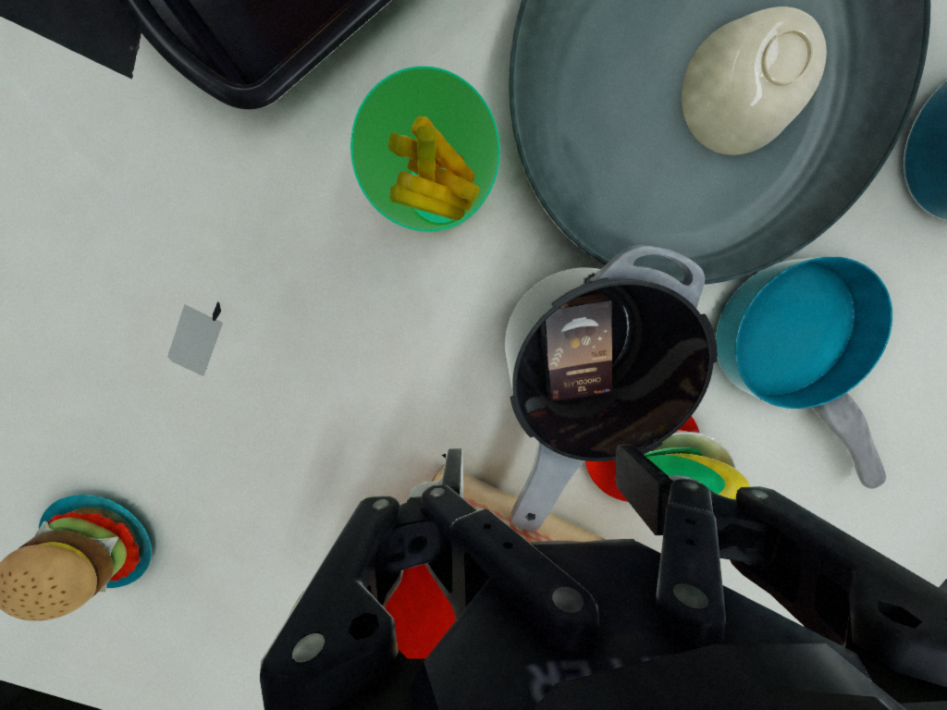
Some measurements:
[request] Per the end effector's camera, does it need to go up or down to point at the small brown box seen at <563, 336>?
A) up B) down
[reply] A
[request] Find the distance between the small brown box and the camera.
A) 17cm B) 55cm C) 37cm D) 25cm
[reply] D
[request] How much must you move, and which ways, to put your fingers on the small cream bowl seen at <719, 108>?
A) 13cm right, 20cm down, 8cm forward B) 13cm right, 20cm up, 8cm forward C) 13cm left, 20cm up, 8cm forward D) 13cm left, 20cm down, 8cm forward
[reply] B
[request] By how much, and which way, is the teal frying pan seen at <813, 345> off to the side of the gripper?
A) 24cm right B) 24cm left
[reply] A
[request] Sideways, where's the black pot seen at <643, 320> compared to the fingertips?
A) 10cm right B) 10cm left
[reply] A
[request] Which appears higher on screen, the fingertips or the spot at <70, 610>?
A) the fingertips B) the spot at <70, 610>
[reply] A
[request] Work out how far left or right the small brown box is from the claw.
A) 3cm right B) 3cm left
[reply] A
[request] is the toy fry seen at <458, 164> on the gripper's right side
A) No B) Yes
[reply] A
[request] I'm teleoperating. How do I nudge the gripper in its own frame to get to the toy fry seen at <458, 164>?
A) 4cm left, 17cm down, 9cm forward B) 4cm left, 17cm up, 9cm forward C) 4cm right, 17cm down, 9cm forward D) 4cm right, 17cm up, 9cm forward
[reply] B
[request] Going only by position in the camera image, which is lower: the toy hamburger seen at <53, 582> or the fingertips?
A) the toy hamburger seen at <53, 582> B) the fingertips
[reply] A
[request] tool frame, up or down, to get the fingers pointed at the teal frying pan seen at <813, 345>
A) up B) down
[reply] A
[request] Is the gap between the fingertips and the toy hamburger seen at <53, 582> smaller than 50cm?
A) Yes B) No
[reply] A
